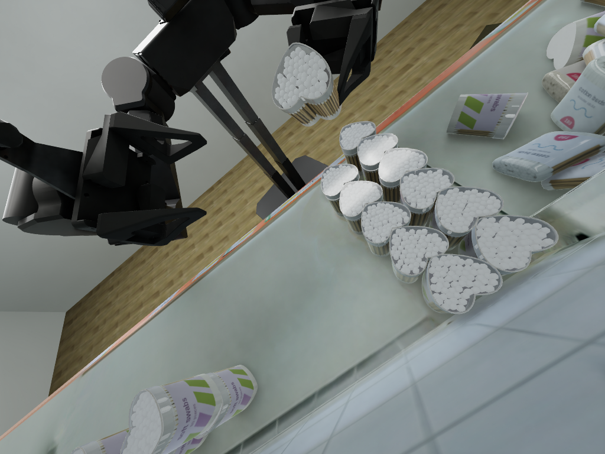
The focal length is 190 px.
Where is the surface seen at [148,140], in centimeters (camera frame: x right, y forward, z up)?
(-16.6, 20.8, 9.3)

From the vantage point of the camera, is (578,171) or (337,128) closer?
(578,171)

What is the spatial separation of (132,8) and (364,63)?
6.391 feet

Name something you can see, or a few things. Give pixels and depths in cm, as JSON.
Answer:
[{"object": "heart swab container", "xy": [324, 108], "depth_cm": 21.8}]

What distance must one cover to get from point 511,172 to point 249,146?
884 millimetres

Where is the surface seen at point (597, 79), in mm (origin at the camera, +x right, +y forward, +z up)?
(332, 218, 166)

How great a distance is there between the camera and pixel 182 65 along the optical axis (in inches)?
20.60

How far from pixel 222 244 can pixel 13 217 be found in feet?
5.853

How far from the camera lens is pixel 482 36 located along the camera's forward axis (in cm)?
109.1

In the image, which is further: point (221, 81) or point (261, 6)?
point (221, 81)

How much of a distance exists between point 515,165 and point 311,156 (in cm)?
172.7

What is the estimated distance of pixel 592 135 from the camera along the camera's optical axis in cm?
22.3

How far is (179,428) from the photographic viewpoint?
0.192m

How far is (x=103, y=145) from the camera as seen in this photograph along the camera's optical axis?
0.604 feet

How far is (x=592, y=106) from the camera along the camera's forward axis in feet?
0.753

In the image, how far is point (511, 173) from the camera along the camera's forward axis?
0.854ft

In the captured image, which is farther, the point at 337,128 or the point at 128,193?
the point at 337,128

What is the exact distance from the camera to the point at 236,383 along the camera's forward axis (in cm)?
27.5
